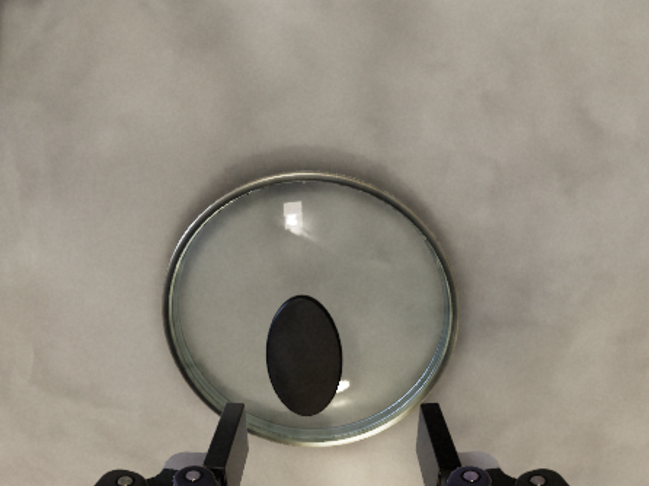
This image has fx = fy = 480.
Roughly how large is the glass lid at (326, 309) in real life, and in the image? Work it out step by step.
Real span: about 16.6 cm
Edge pixels: (161, 309), (459, 309)
Span in pixels = 459 - 161 = 298 px
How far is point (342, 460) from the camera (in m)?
0.280
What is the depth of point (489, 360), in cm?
27.0
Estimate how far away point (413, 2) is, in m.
0.245
